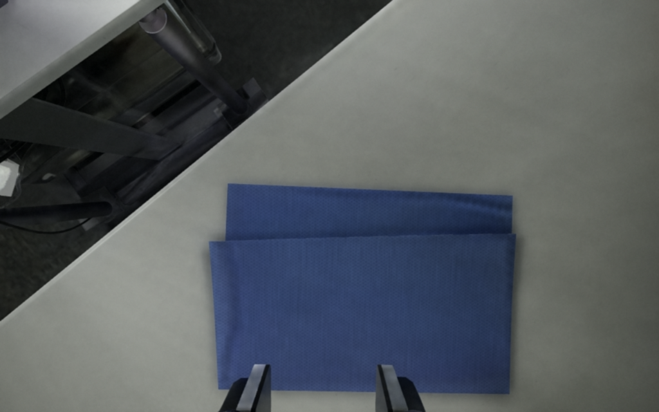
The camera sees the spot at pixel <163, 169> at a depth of 1.085 m.
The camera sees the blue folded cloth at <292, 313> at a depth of 0.273 m.
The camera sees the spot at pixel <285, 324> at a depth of 0.273 m.
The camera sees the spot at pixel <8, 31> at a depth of 0.413 m.
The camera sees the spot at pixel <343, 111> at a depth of 0.272 m.
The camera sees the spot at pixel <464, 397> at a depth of 0.281 m.
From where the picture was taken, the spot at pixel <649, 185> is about 0.276 m away.
